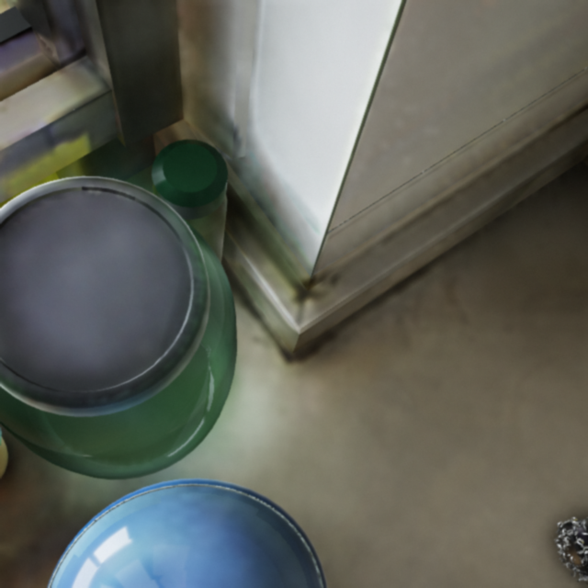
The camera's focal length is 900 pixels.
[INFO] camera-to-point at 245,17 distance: 33.1 centimetres
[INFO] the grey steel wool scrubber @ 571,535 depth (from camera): 46.9 centimetres
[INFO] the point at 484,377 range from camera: 50.9 centimetres
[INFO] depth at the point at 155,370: 32.4 centimetres
